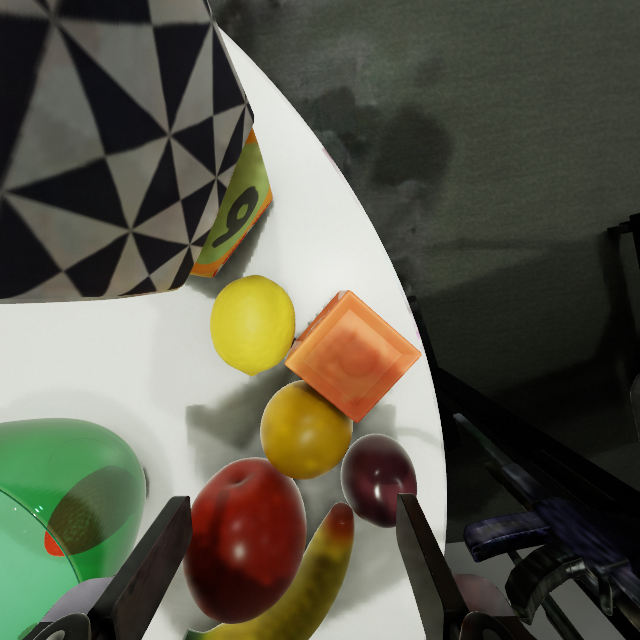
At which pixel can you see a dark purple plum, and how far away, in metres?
[387, 469], 0.151 metres

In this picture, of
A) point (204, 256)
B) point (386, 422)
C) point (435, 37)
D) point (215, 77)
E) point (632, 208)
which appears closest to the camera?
point (215, 77)

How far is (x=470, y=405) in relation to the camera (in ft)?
1.936

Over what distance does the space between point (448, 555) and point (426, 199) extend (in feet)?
4.655

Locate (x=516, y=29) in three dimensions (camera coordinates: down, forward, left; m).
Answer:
(-0.971, 0.803, -0.657)

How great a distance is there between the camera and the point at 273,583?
0.130 meters

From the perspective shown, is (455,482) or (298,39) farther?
(455,482)

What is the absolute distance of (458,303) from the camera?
918 millimetres

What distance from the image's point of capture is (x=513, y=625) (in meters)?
0.060

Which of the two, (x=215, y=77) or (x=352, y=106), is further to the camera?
(x=352, y=106)

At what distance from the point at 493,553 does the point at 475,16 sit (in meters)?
1.403

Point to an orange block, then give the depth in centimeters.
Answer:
[327, 352], 13.3 centimeters

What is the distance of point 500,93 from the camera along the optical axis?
82.8cm

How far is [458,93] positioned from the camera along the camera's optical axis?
0.828 meters

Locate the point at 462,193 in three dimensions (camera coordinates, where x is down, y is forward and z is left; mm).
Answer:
(-457, 868, -515)

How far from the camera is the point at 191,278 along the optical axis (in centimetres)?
17.8

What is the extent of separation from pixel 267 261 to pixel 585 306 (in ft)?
4.234

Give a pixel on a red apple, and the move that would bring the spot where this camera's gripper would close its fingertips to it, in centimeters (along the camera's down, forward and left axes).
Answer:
(255, 541), offset (3.9, 1.6, 2.4)

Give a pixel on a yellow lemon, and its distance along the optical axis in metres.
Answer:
(269,316), 0.131 metres

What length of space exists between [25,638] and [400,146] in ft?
3.634

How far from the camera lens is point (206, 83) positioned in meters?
0.061
